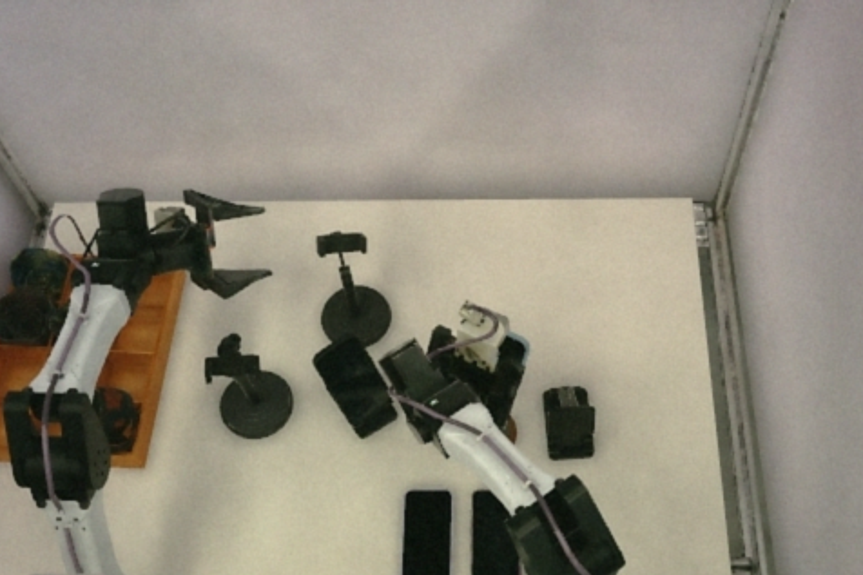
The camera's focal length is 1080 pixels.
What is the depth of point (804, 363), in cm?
143.7
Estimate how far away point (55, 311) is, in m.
1.727
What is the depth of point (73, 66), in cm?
162.5
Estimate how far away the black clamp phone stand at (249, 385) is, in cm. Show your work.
Real size ≈ 9.6 cm
Edges: (221, 414), (265, 370)
Apparent size = sqrt((265 - 221)^2 + (414 - 370)^2) = 62 px
Depth = focal length * real size / apparent size = 1080 * 9.6 / 62 = 167.2 cm
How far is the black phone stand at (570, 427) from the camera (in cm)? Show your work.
Real size ≈ 11.0 cm
Edges: (567, 386), (573, 458)
Apparent size = sqrt((573 - 567)^2 + (458 - 386)^2) = 72 px
Depth = focal length * real size / apparent size = 1080 * 11.0 / 72 = 165.0 cm
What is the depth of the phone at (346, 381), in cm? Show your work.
Real size ≈ 7.3 cm
Edges: (331, 392), (373, 364)
Apparent size = sqrt((373 - 331)^2 + (392 - 364)^2) = 50 px
Depth = focal length * real size / apparent size = 1080 * 7.3 / 50 = 157.7 cm
